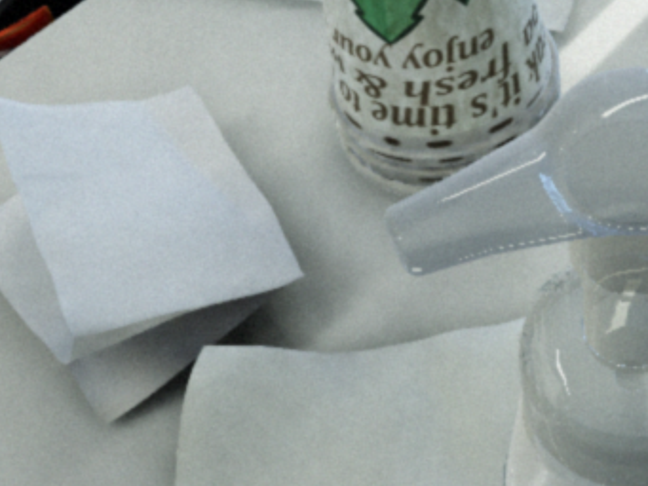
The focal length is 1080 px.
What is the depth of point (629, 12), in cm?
45.5
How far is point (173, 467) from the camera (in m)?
0.343
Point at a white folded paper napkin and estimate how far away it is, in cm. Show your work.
Position in the image: (132, 205)
Edges: (3, 295), (218, 128)
Apparent span = √((218 − 3)² + (295 − 128)²) = 272 px
Physical span ≈ 9.8 cm
Depth = focal length × physical span ÷ apparent span = 1080 × 9.8 ÷ 272 = 38.9 cm
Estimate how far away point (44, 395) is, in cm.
36.9
